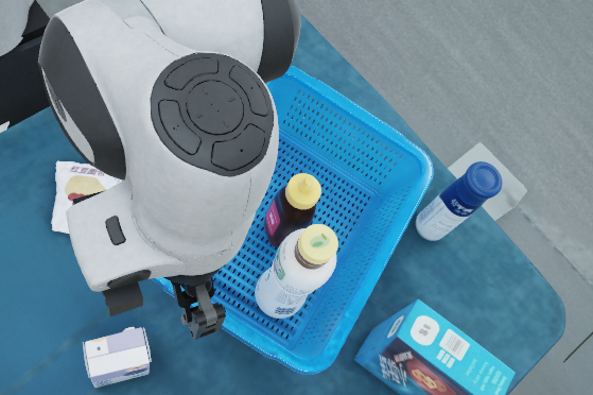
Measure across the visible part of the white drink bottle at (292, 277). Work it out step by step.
True size ≈ 5.6 cm
Edge pixels: (272, 261), (311, 292)
Size in the image = √((311 − 272)² + (292 − 261)²) = 50 px
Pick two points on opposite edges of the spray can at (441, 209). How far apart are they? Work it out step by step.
True size ≈ 4.9 cm
Edge pixels: (432, 199), (457, 225)
Size in the image = √((457 − 432)² + (225 − 199)²) = 36 px
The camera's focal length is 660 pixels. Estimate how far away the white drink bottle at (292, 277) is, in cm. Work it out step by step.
Depth = focal length × true size / size in the image = 660 × 5.6 / 50 = 73.9 cm
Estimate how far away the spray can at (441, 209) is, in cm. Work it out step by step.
Depth = focal length × true size / size in the image = 660 × 4.9 / 36 = 89.8 cm
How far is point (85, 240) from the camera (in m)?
0.46
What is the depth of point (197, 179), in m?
0.36
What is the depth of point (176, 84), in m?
0.35
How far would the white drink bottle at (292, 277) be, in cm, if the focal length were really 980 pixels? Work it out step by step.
Depth = focal length × true size / size in the image = 980 × 5.6 / 50 = 109.8 cm
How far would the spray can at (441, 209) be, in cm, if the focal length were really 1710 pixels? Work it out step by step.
Depth = focal length × true size / size in the image = 1710 × 4.9 / 36 = 232.8 cm
